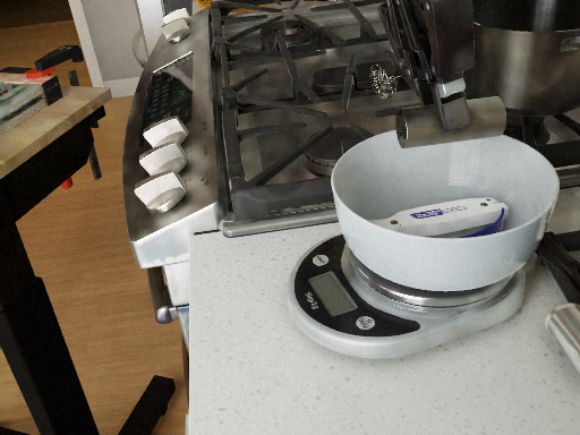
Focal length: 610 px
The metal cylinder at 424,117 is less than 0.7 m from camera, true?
yes
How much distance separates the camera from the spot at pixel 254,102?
0.818 m
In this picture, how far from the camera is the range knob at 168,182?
0.660 m
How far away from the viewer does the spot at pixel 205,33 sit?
1.117 m
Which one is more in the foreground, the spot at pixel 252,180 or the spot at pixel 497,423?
the spot at pixel 497,423
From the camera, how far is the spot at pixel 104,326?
1.862 m
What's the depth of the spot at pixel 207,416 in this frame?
0.453 m
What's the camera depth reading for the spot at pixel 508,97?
0.685 m
